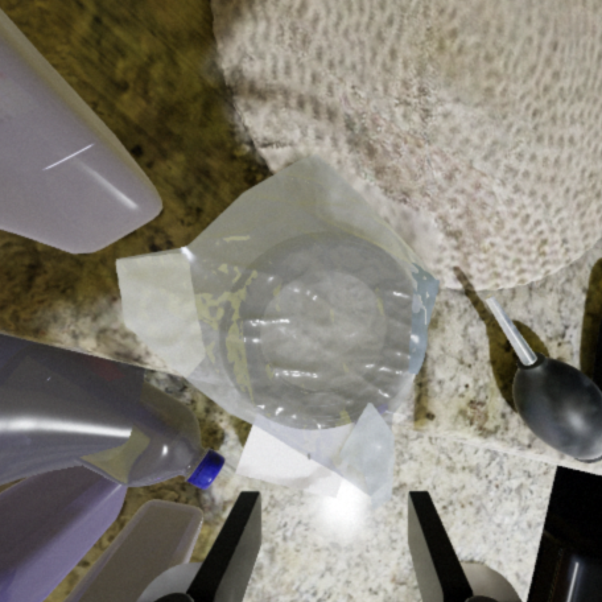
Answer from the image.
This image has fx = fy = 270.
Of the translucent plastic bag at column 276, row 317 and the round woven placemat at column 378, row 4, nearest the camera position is the translucent plastic bag.
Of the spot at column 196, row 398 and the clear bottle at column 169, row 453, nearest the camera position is the clear bottle at column 169, row 453.
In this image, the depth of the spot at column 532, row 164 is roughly 7.9 inches.
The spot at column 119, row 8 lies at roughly 8.3 inches from the camera.
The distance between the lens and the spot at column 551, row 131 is 8.1 inches.
